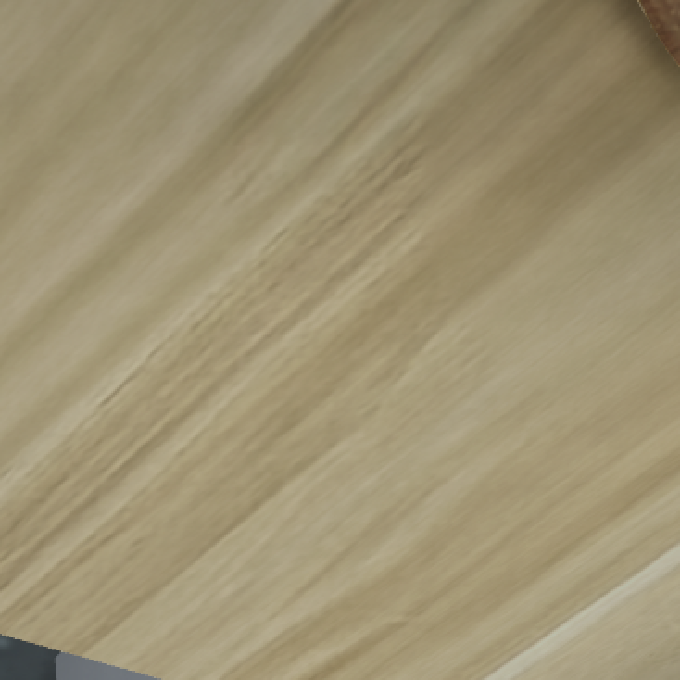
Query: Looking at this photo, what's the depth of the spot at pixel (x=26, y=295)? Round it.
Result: 20 cm
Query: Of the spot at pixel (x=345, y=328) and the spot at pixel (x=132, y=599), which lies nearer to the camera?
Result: The spot at pixel (x=345, y=328)
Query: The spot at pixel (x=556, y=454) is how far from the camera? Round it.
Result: 25 cm
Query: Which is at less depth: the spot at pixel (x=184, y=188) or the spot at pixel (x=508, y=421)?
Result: The spot at pixel (x=184, y=188)
